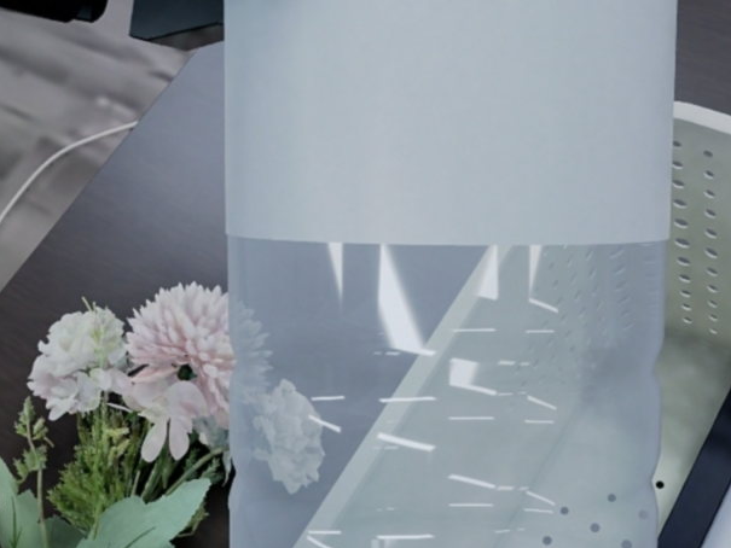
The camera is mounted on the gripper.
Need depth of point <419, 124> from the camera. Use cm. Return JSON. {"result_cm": 11.3}
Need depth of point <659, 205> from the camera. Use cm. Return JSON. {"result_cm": 12.7}
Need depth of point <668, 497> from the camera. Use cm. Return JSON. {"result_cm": 40.1}
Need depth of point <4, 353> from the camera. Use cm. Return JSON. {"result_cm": 54.6}
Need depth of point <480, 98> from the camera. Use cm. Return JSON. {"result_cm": 11.2}
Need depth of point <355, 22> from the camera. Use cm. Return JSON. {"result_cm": 11.4}
